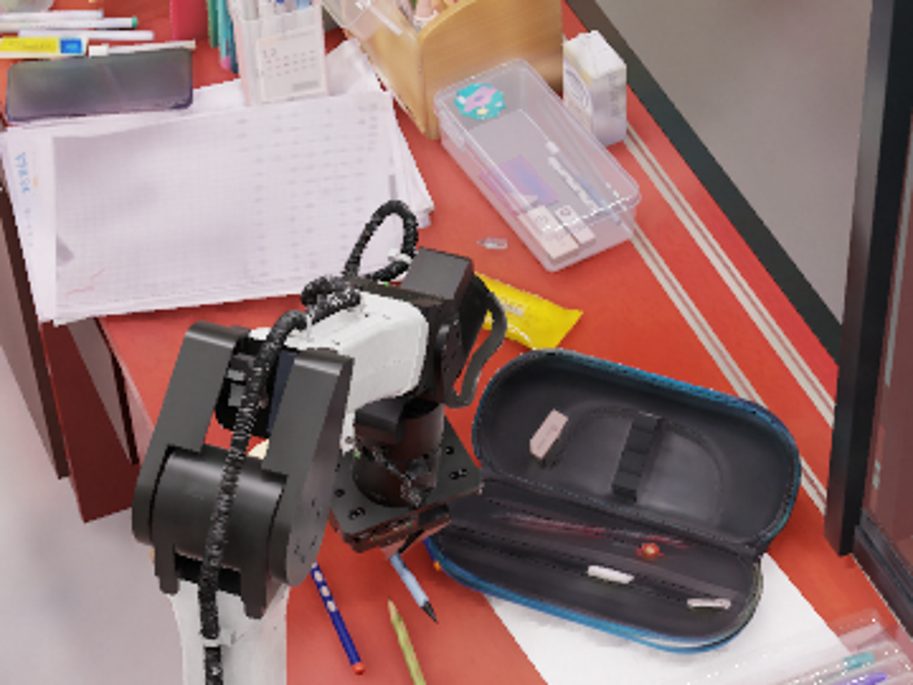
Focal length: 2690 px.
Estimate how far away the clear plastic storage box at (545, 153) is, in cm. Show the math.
Actual span: about 9.4 cm
Endpoints: (489, 202), (582, 123)
Apparent span = sqrt((582 - 489)^2 + (202 - 123)^2) = 122 px
Depth = focal length * actual span / apparent span = 2690 * 9.4 / 122 = 207.3 cm
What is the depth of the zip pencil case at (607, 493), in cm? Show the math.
Actual span: about 21.4 cm
Endpoints: (474, 451), (767, 545)
Apparent span = sqrt((767 - 474)^2 + (545 - 451)^2) = 308 px
Depth = focal length * actual span / apparent span = 2690 * 21.4 / 308 = 186.9 cm
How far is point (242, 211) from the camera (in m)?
2.128
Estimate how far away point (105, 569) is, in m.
2.886
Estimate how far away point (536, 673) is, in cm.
180.6
